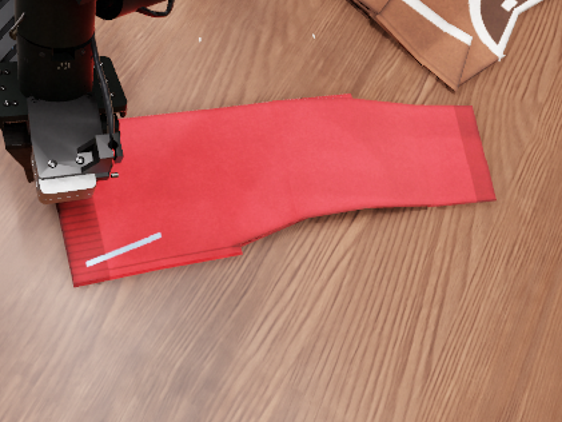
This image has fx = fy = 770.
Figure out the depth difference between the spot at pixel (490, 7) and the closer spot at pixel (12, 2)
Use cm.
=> 17.5 cm.
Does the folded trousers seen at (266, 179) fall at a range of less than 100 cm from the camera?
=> Yes.
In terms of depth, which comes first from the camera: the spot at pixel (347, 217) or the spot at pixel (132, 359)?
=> The spot at pixel (132, 359).
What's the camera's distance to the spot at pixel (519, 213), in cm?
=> 83.5 cm.
